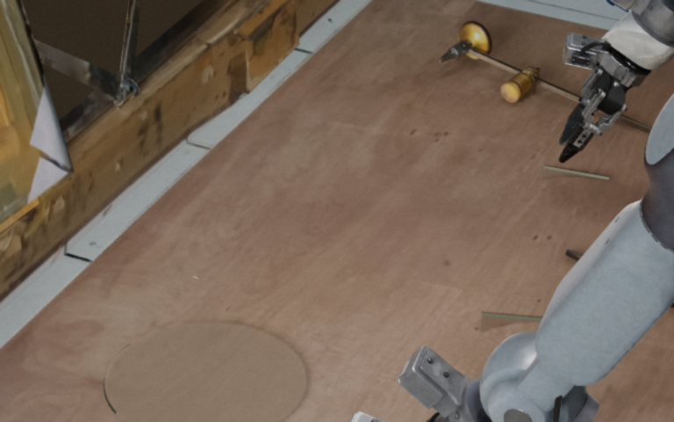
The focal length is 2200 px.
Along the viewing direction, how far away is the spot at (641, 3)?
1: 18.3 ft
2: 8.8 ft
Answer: 2
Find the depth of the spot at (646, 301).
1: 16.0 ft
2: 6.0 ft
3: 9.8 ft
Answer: 2
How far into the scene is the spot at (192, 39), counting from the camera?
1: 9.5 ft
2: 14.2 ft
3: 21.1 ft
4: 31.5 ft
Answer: 1
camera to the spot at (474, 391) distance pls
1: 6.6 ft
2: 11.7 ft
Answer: 1
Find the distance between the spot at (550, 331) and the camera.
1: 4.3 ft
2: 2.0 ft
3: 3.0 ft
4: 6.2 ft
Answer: 4
